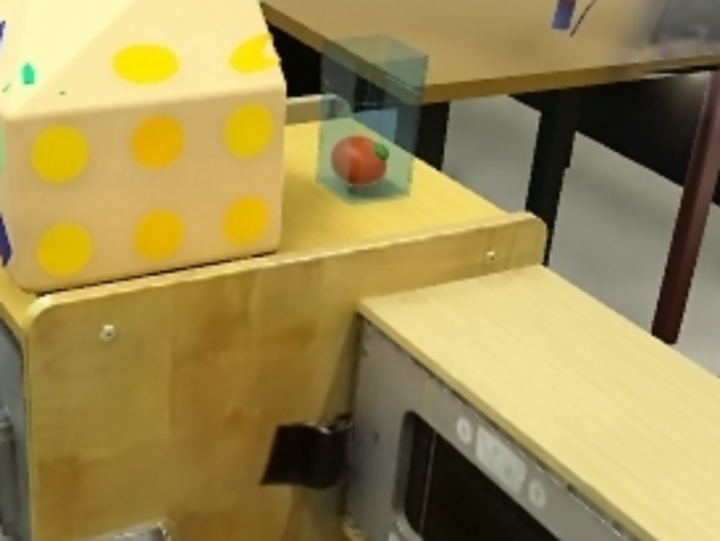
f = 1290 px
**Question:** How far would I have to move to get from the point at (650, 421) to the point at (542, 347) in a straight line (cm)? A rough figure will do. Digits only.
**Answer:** 10

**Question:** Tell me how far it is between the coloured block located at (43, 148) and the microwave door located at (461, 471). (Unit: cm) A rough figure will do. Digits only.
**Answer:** 32

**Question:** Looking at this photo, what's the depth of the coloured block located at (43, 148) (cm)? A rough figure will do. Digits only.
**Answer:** 75

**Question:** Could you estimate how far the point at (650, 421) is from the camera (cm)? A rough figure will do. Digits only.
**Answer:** 75

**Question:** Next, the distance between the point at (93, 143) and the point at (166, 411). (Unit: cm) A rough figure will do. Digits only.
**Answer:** 17

